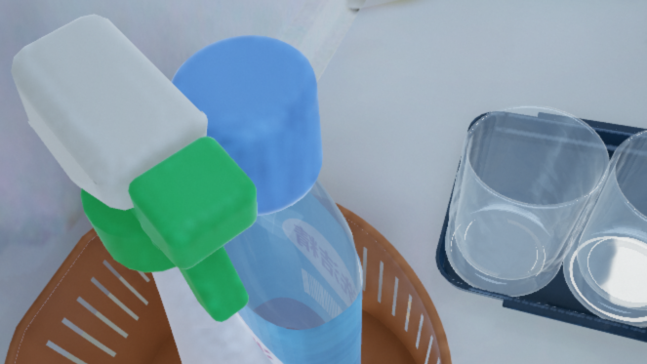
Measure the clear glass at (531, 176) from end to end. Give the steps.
True size ≈ 10.4 cm
Edges: (503, 294), (548, 106)
Size in pixels = √((548 − 503)² + (294 − 106)²) = 193 px
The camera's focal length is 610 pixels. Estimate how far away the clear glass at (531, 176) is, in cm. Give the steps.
Distance = focal length × true size / size in pixels = 610 × 10.4 / 193 = 32.9 cm
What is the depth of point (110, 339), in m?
0.333
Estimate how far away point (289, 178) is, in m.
0.175
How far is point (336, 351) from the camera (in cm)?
23.5
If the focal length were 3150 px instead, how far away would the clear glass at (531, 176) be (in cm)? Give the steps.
Distance = focal length × true size / size in pixels = 3150 × 10.4 / 193 = 169.7 cm
